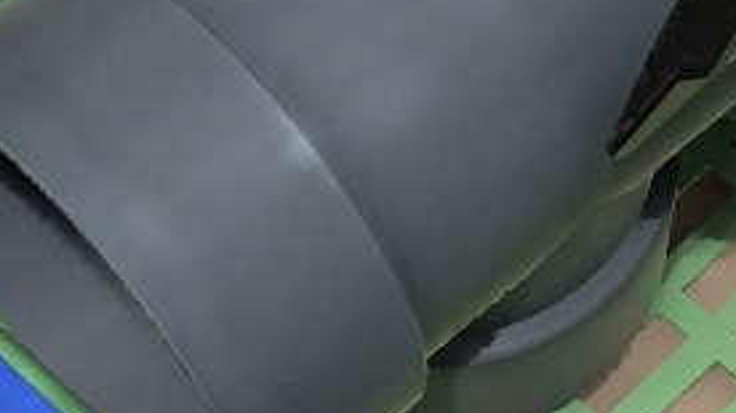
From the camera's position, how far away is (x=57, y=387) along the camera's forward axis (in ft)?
1.706

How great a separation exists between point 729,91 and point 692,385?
87 millimetres

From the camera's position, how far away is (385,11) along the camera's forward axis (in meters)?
0.560

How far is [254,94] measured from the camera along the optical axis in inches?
21.49

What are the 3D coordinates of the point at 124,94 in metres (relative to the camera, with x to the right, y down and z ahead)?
(-0.043, -0.020, 0.545)

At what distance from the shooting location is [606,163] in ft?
1.928

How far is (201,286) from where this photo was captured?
1.764 ft

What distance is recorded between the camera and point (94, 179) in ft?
1.763

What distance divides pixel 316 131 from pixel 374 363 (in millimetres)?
45

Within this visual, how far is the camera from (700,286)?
26.80 inches

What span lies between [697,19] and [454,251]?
65mm

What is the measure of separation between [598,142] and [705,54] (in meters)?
0.044

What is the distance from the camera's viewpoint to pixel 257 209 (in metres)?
0.542

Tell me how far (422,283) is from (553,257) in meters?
0.044

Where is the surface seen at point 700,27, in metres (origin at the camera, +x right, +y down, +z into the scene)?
(0.058, -0.031, 0.543)

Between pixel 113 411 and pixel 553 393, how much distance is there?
0.093 metres

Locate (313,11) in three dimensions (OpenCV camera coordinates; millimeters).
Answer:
(-10, -35, 558)

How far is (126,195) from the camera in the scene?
0.537 m

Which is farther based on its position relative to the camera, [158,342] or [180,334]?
[158,342]
